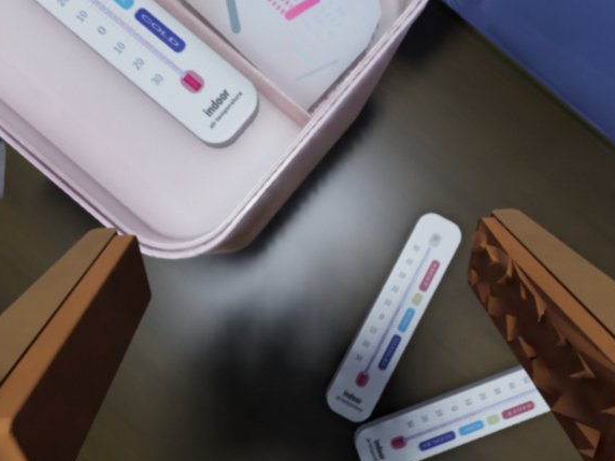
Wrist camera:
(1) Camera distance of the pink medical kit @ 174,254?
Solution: The pink medical kit @ 174,254 sits about 148 mm away.
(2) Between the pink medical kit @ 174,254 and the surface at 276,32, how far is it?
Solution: approx 96 mm
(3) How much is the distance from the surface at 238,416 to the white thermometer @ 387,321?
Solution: Somewhere around 115 mm.
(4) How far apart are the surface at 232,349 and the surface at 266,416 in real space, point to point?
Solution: Roughly 48 mm.
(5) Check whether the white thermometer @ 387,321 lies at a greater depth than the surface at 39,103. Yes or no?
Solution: Yes
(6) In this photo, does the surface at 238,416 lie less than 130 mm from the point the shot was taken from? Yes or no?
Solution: No
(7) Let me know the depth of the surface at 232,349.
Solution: Roughly 276 mm.
